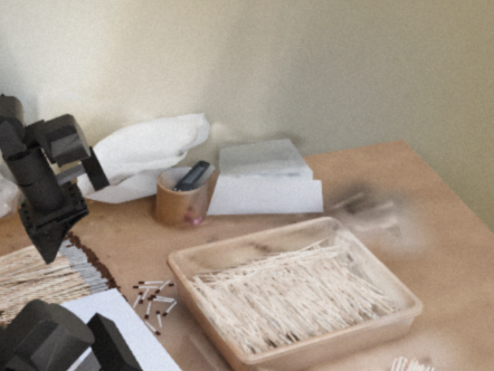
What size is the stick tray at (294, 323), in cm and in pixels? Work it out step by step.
Actual size ≈ 32.4 cm
Opposite edges: (199, 322), (382, 262)
Size in pixels = √((382 − 199)² + (322 − 262)²) = 193 px
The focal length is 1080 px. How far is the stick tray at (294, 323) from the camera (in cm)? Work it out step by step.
Depth = focal length × actual size ÷ size in pixels = 1080 × 32.4 ÷ 193 = 181.3 cm
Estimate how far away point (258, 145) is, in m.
2.045
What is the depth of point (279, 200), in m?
1.994
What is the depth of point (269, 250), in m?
1.853
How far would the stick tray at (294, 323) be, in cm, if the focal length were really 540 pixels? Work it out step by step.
Depth = focal length × actual size ÷ size in pixels = 540 × 32.4 ÷ 193 = 90.7 cm
